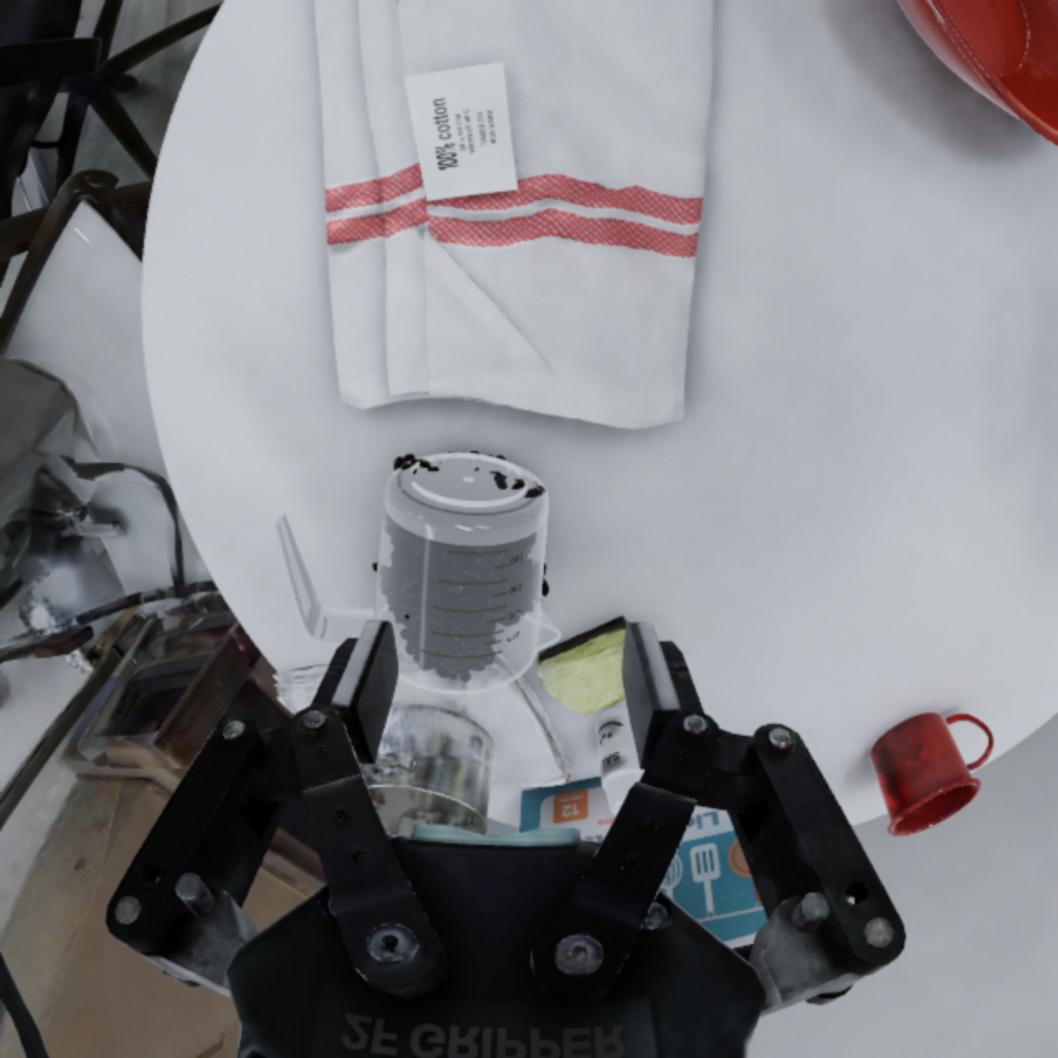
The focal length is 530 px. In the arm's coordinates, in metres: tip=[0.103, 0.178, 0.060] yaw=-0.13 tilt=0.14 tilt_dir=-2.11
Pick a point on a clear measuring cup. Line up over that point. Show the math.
Clear measuring cup: at (471, 574)
Where the gripper would land: (521, 529)
Offset right in the image ≈ -0.019 m
Offset up in the image ≈ -0.013 m
Image right, in the arm's axes = (cos(yaw), sin(yaw)) = (cos(-0.13), sin(-0.13)) = (0.992, -0.130)
Image up, in the arm's axes = (-sin(yaw), cos(yaw)) = (0.130, 0.992)
Move = offset right × image right + offset up × image up = -0.019 × (0.992, -0.130) + (-0.013) × (0.130, 0.992) = (-0.021, -0.010) m
New position = tip + move = (0.103, 0.178) + (-0.021, -0.010) = (0.082, 0.168) m
Length of the move = √((-0.021)² + (-0.010)²) = 0.023 m
Lined up before moving (within 0.02 m)? 0.023 ≥ 0.02, so no
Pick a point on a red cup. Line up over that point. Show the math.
Red cup: at (910, 762)
Where the gripper would land: (521, 529)
Offset right in the image ≈ 0.312 m
Offset up in the image ≈ -0.229 m
Image right, in the arm's axes = (cos(yaw), sin(yaw)) = (cos(-0.13), sin(-0.13)) = (0.992, -0.130)
Image up, in the arm's axes = (-sin(yaw), cos(yaw)) = (0.130, 0.992)
Move = offset right × image right + offset up × image up = 0.312 × (0.992, -0.130) + (-0.229) × (0.130, 0.992) = (0.280, -0.268) m
New position = tip + move = (0.103, 0.178) + (0.280, -0.268) = (0.383, -0.090) m
Length of the move = √(0.280² + (-0.268)²) = 0.388 m
Lined up before moving (within 0.02 m)? 0.388 ≥ 0.02, so no
